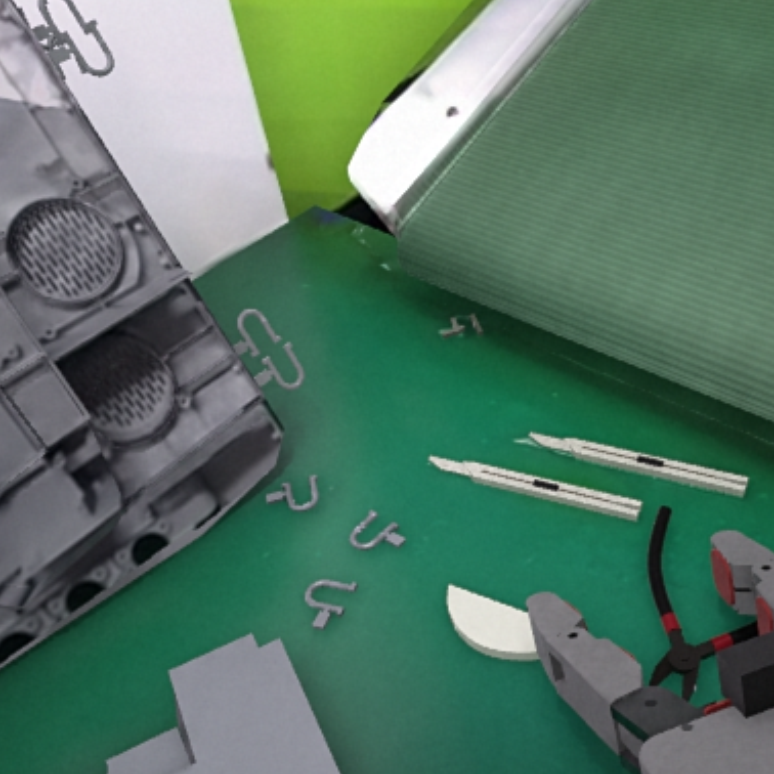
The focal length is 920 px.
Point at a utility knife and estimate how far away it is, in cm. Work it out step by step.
Pixel: (625, 506)
Endpoints: (432, 461), (640, 511)
Span in pixels = √((640 − 432)² + (511 − 461)²) = 214 px
Physical span ≈ 16.6 cm
Distance = focal length × physical span / span in pixels = 920 × 16.6 / 214 = 71.4 cm
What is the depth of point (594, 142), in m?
0.789
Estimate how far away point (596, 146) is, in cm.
78.6
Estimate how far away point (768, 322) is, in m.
0.650
